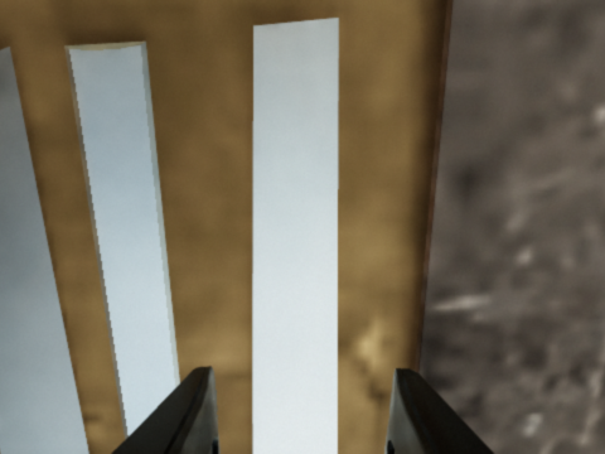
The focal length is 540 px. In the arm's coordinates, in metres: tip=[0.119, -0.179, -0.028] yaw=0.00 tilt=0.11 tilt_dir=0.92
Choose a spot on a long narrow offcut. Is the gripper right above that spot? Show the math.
Long narrow offcut: pixel (23, 402)
Going straight down, the gripper lands at: (289, 284)
Error right in the picture ≈ -0.072 m
Error up in the picture ≈ -0.034 m
Picture right, in the arm's axes = (cos(yaw), sin(yaw)) = (cos(0.00), sin(0.00)) = (1.000, 0.000)
Picture up, in the arm's axes = (-sin(yaw), cos(yaw)) = (0.000, 1.000)
Move = error right × picture right + error up × picture up = -0.072 × (1.000, 0.000) + (-0.034) × (0.000, 1.000) = (-0.072, -0.034) m
New position = tip + move = (0.119, -0.179) + (-0.072, -0.034) = (0.047, -0.213) m
Length of the move = √((-0.072)² + (-0.034)²) = 0.080 m
Lined up (within 0.02 m)? 0.080 ≥ 0.02, so no
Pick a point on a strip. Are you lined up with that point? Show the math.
Strip: pixel (136, 222)
Going straight down, the gripper lands at: (289, 284)
Error right in the picture ≈ -0.036 m
Error up in the picture ≈ 0.018 m
Picture right, in the arm's axes = (cos(yaw), sin(yaw)) = (cos(0.00), sin(0.00)) = (1.000, 0.000)
Picture up, in the arm's axes = (-sin(yaw), cos(yaw)) = (0.000, 1.000)
Move = error right × picture right + error up × picture up = -0.036 × (1.000, 0.000) + 0.018 × (0.000, 1.000) = (-0.036, 0.018) m
New position = tip + move = (0.119, -0.179) + (-0.036, 0.018) = (0.083, -0.161) m
Length of the move = √((-0.036)² + 0.018²) = 0.040 m
Lined up (within 0.02 m)? 0.040 ≥ 0.02, so no
